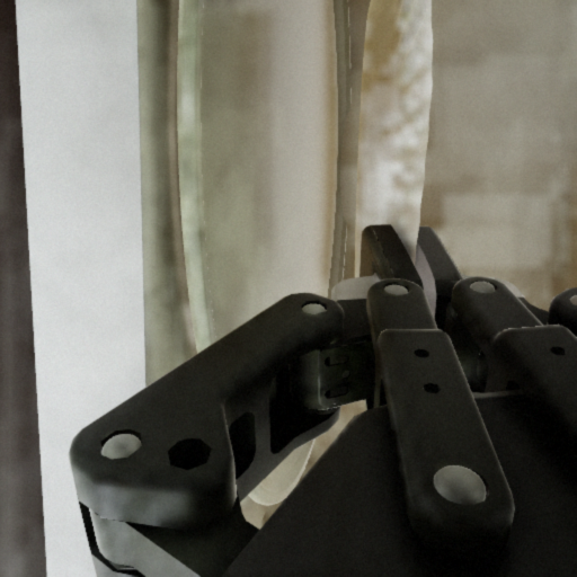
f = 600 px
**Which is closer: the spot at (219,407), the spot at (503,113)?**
spot at (219,407)

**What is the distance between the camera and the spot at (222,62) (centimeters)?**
16.6

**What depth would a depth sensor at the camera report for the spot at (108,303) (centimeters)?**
13.8

